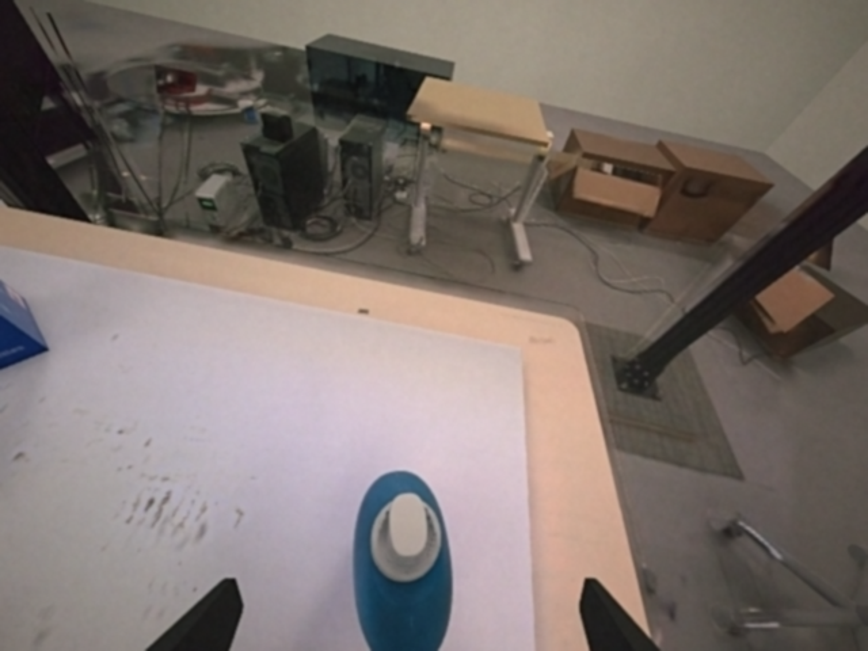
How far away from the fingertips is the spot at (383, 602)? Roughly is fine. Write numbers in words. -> eight centimetres
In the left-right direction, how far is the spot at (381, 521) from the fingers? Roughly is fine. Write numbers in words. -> left by two centimetres
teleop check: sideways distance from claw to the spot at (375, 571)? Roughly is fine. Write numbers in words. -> left by two centimetres
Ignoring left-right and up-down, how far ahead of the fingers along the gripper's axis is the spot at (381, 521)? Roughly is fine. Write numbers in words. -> five centimetres
